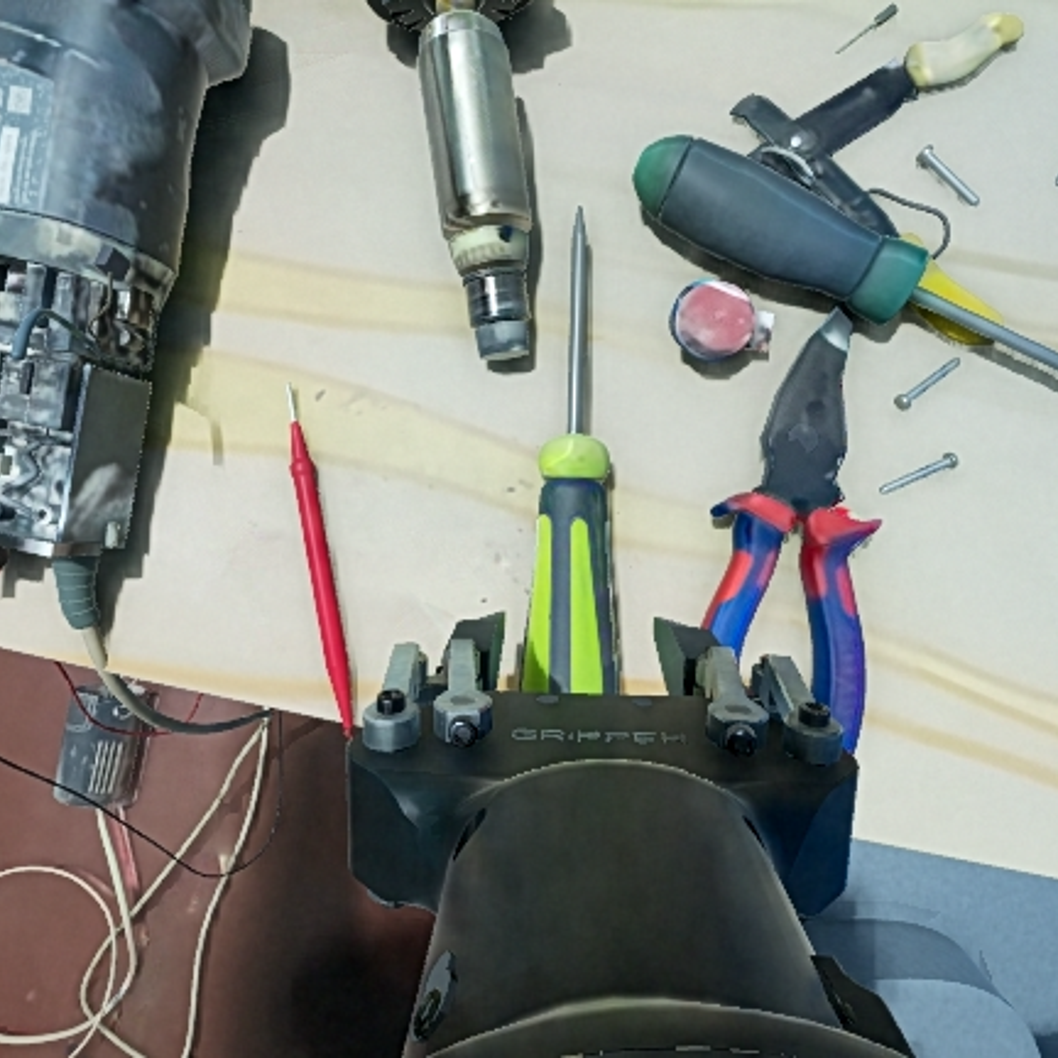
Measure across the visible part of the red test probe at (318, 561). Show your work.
Actual size ≈ 14.0 cm
Edge pixels: (287, 382), (347, 728)
Apparent size = √((347 - 287)² + (728 - 382)²) = 351 px
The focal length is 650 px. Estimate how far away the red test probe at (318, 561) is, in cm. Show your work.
Distance = focal length × actual size / apparent size = 650 × 14.0 / 351 = 25.9 cm
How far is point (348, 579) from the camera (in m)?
0.261
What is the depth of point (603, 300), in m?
0.265
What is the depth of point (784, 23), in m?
0.270
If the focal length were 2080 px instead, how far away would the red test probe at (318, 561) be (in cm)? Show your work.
Distance = focal length × actual size / apparent size = 2080 × 14.0 / 351 = 83.0 cm
